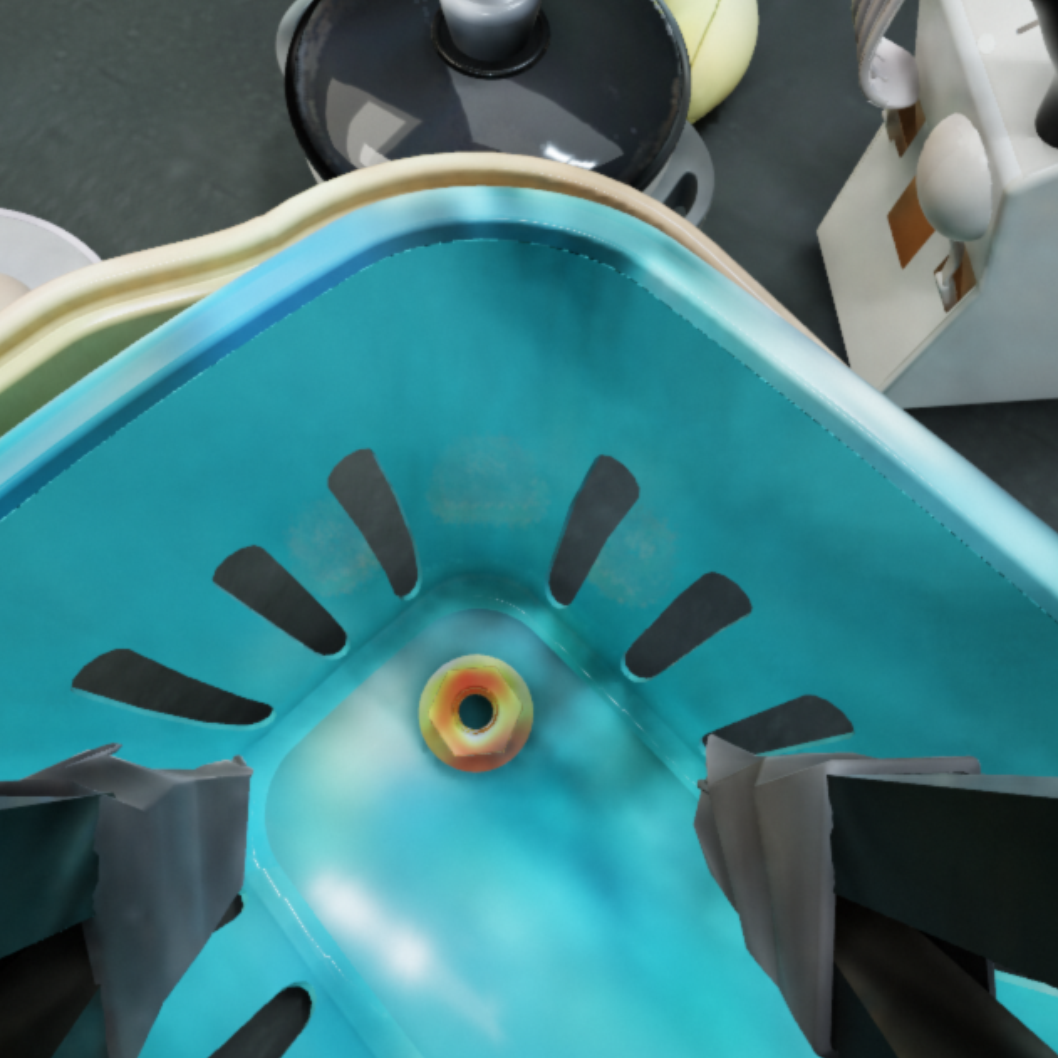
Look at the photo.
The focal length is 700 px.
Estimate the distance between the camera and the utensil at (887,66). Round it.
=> Approximately 18 centimetres
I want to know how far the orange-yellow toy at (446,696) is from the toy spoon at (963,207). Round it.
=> Approximately 17 centimetres
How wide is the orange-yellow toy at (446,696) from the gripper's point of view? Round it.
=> Approximately 3 centimetres
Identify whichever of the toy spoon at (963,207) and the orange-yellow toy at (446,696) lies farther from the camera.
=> The orange-yellow toy
